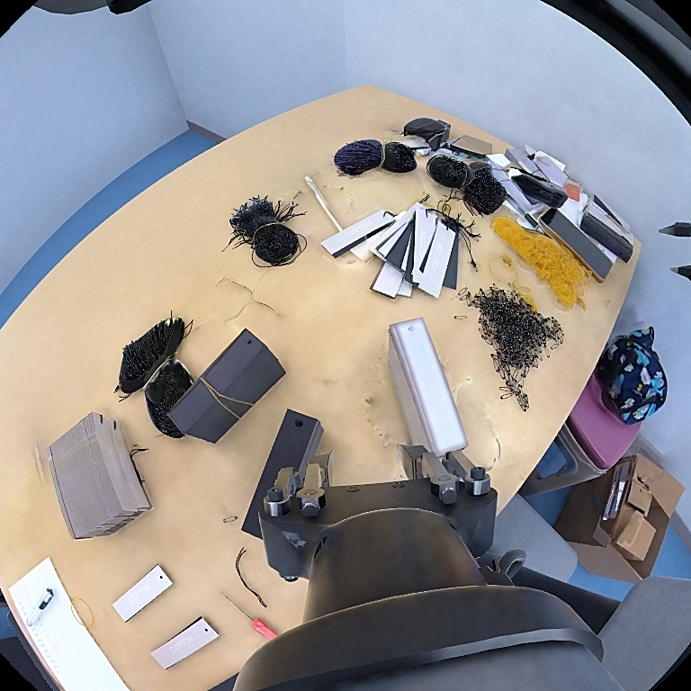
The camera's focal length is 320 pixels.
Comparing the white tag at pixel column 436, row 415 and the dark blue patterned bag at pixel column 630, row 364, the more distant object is the dark blue patterned bag.
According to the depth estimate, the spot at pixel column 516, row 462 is 333 mm from the camera.
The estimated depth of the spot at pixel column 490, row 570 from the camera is 55 mm.
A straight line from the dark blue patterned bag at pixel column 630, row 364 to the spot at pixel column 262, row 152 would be 973 mm long.
